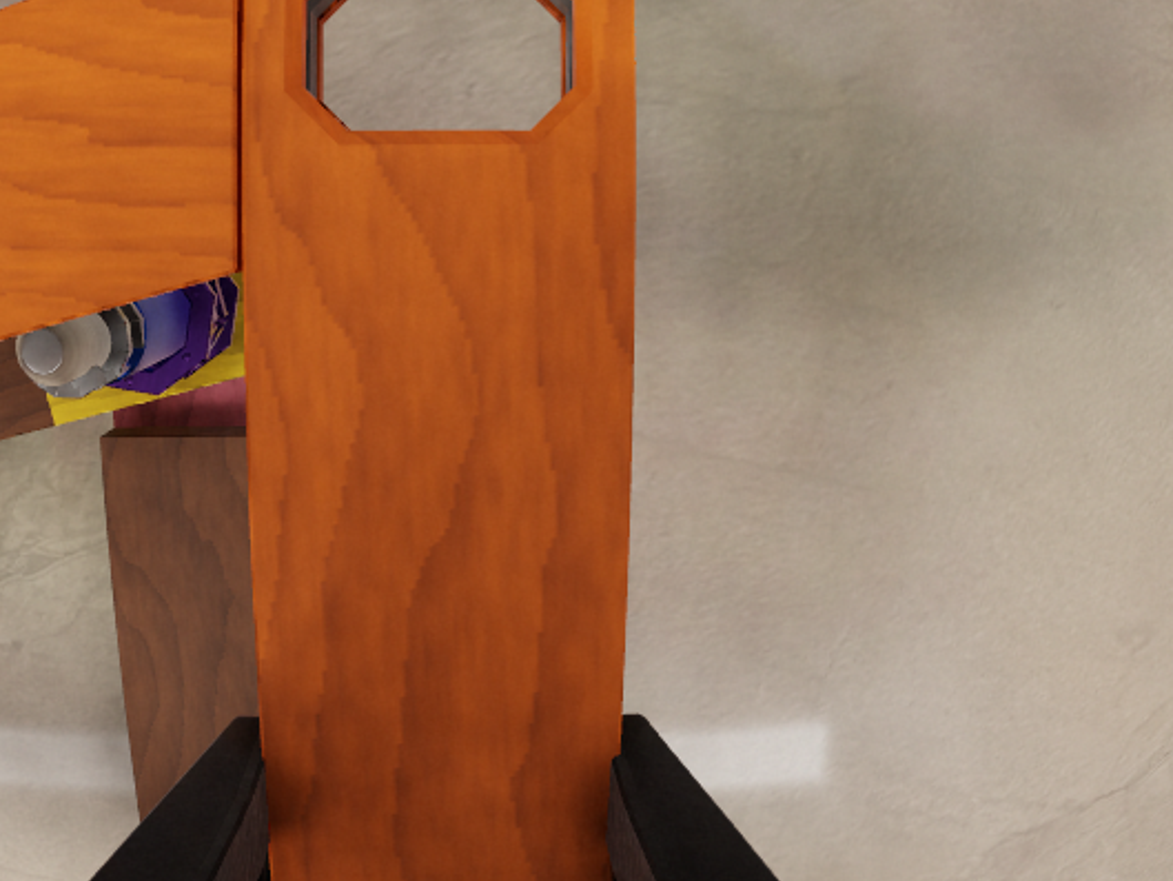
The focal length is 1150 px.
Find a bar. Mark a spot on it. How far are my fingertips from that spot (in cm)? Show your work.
Where the fingertips would meet: at (443, 762), depth ≈ 10.3 cm
Bar: at (440, 511), depth ≈ 8.9 cm
Ahead = object depth - fingertip depth = 8.9 - 10.3 = -1.4 cm
Right of the fingertips ≈ 0.0 cm
Down from the fingertips ≈ -2.7 cm
Distance = √(ahead² + right² + down²) = √((-1.4)² + 0.0² + (-2.7)²) = 3.0 cm
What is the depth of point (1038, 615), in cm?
20.1
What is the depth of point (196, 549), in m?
0.173
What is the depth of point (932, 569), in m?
0.200
